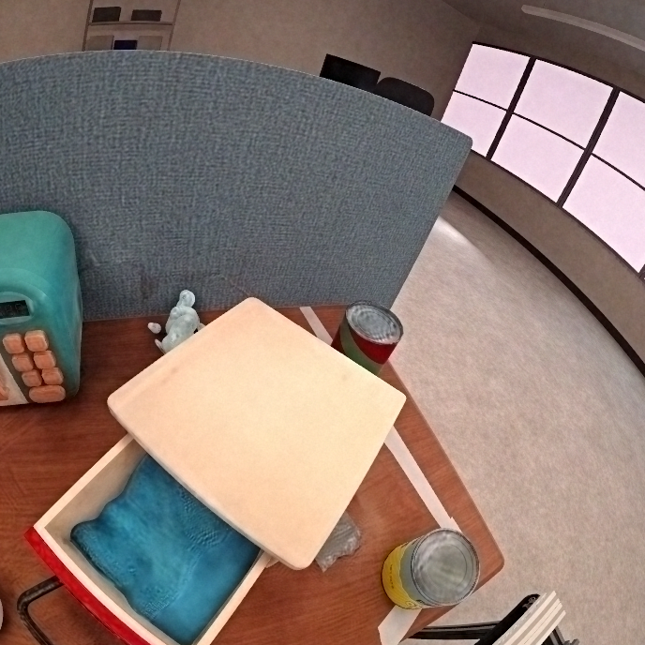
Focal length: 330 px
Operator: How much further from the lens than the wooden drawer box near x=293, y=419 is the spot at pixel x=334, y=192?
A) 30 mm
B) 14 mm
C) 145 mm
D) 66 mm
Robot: C)
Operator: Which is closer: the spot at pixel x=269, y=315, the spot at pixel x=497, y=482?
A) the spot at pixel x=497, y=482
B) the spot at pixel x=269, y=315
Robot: B)
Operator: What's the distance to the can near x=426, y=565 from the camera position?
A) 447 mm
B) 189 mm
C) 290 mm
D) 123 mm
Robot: B)
